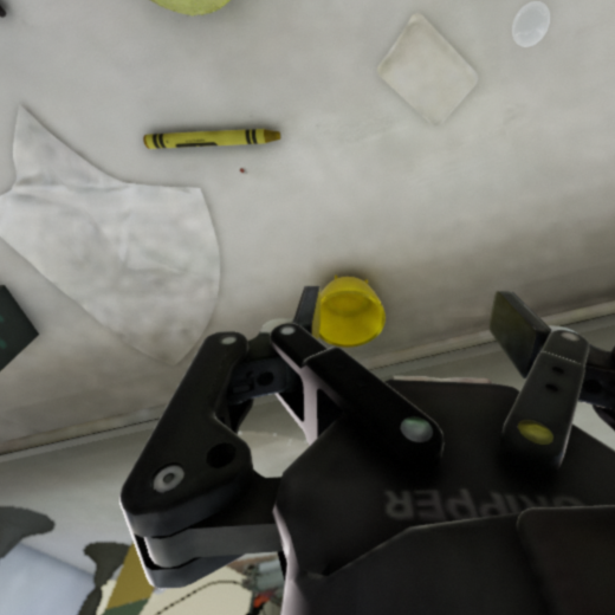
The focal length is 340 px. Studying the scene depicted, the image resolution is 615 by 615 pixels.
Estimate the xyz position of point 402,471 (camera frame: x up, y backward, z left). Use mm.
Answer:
(-33, -72, -21)

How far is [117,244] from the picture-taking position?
283 mm

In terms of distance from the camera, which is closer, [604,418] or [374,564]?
[374,564]

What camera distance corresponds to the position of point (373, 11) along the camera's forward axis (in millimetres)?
173

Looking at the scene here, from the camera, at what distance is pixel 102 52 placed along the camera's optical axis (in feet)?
0.669

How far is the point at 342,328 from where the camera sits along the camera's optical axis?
303 mm

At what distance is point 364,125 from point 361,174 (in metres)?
0.032

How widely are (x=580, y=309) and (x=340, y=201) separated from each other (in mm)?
249

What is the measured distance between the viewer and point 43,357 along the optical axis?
0.380 m

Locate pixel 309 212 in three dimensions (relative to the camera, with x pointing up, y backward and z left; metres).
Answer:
(0.075, -0.255, -0.005)

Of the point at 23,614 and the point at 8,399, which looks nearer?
the point at 23,614

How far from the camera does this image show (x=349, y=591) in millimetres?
43

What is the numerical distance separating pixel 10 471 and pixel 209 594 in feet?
1.039

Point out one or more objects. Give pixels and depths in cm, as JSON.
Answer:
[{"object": "yellow cup", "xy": [356, 319], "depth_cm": 30.4}, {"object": "white tissue", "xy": [138, 293], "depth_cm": 31.3}]

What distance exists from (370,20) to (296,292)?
0.663 feet

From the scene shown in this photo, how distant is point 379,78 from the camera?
19.4 cm

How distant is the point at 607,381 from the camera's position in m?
0.101

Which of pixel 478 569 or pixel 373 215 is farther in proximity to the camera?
pixel 373 215
